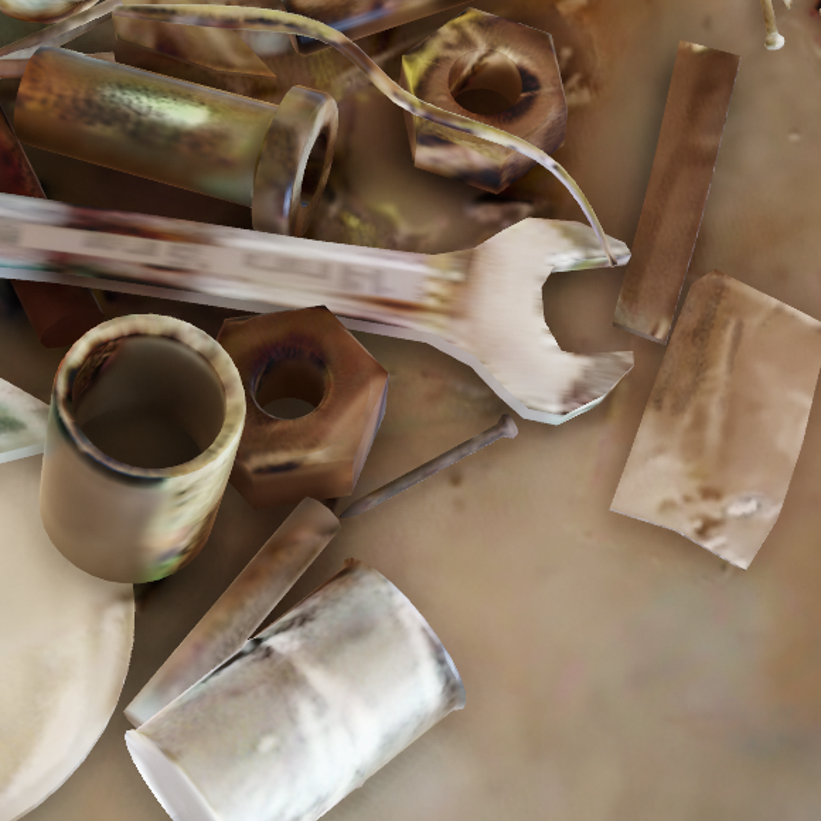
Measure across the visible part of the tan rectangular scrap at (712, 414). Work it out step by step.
Physical size ≈ 2.5 cm
Opposite edges: (651, 392), (800, 445)
Size in the image = √((800 - 651)² + (445 - 392)²) = 158 px
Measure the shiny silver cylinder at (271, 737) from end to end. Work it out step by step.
Physical size ≈ 4.9 cm
Opposite edges: (172, 818), (422, 617)
Size in the image = √((422 - 172)² + (818 - 617)²) = 321 px
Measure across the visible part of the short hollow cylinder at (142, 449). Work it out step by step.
Physical size ≈ 2.9 cm
Opposite edges: (45, 435), (233, 463)
Size in the image = √((233 - 45)² + (463 - 435)²) = 190 px
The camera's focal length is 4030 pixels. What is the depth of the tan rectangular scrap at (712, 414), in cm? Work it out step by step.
Distance from the camera = focal length × physical size / size in the image = 4030 × 2.5 / 158 = 63.8 cm
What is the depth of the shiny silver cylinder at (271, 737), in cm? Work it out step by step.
Distance from the camera = focal length × physical size / size in the image = 4030 × 4.9 / 321 = 61.5 cm
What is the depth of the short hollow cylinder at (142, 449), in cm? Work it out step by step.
Distance from the camera = focal length × physical size / size in the image = 4030 × 2.9 / 190 = 61.5 cm
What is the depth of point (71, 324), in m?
0.640
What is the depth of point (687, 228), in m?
0.654
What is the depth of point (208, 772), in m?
0.590
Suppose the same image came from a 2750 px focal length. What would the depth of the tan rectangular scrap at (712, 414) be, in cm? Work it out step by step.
Distance from the camera = focal length × physical size / size in the image = 2750 × 2.5 / 158 = 43.5 cm
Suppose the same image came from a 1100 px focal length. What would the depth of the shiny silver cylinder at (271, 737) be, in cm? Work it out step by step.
Distance from the camera = focal length × physical size / size in the image = 1100 × 4.9 / 321 = 16.8 cm
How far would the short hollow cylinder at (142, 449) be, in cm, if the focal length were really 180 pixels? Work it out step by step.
Distance from the camera = focal length × physical size / size in the image = 180 × 2.9 / 190 = 2.7 cm
